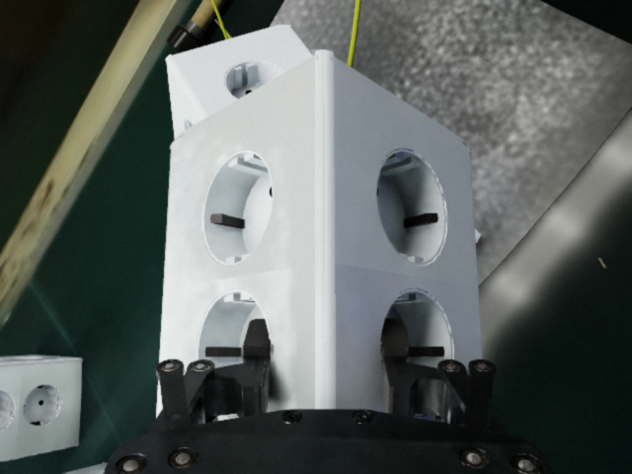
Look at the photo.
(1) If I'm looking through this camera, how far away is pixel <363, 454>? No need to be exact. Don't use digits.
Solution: Twelve centimetres
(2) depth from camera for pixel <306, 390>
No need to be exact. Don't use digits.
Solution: Sixteen centimetres
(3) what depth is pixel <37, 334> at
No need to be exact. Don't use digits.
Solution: Sixty-four centimetres
